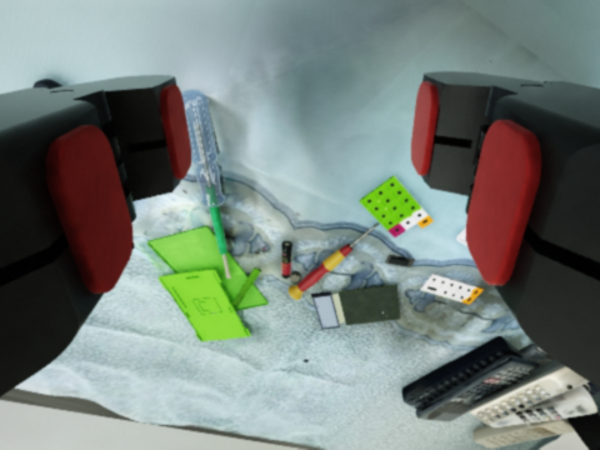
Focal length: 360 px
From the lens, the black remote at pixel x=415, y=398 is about 48.4 cm away.
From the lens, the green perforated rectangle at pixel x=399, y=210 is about 32.9 cm away.
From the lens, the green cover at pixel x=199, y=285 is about 38.6 cm away.
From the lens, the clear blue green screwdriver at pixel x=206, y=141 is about 27.7 cm away.
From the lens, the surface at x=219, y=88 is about 27.2 cm away.
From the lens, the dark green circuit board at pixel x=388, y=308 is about 40.4 cm away.
